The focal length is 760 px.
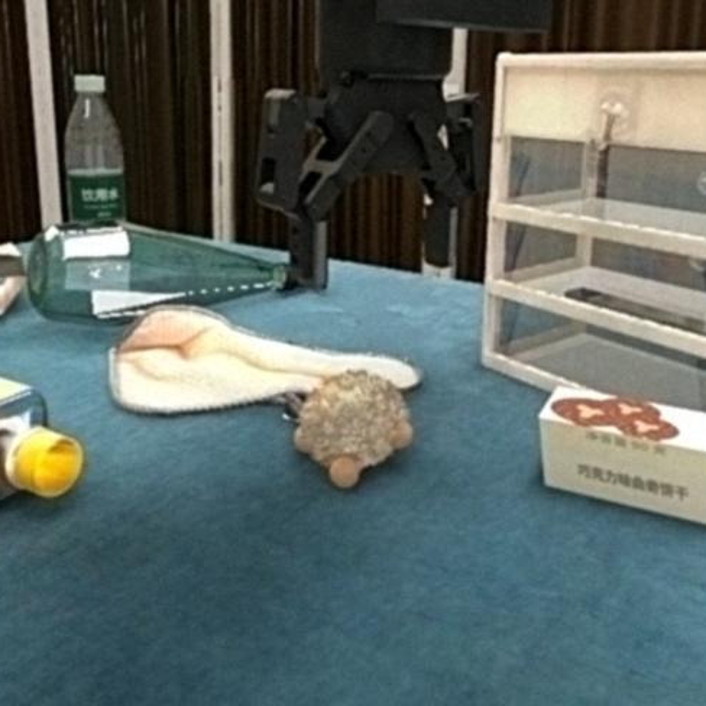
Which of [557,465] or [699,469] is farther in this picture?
[557,465]

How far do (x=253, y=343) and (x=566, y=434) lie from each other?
0.29 m

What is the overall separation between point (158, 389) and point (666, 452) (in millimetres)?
352

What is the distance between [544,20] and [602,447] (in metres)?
0.23

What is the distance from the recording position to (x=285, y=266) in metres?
0.81

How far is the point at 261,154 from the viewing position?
0.38 metres

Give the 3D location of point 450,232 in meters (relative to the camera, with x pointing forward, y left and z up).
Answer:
(0.445, -0.059, 0.073)

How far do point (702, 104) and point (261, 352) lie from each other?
378 mm

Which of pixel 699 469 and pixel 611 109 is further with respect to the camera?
pixel 611 109

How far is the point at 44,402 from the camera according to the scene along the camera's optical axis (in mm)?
443

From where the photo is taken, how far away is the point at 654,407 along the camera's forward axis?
1.458ft

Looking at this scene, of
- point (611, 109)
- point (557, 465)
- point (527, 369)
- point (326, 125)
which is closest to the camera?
point (326, 125)

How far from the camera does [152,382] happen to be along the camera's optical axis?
589 mm

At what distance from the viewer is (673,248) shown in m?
0.47

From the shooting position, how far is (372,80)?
38.0 cm

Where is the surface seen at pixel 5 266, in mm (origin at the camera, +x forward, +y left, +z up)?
(770, 350, 90)

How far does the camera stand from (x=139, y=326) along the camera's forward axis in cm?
66.4
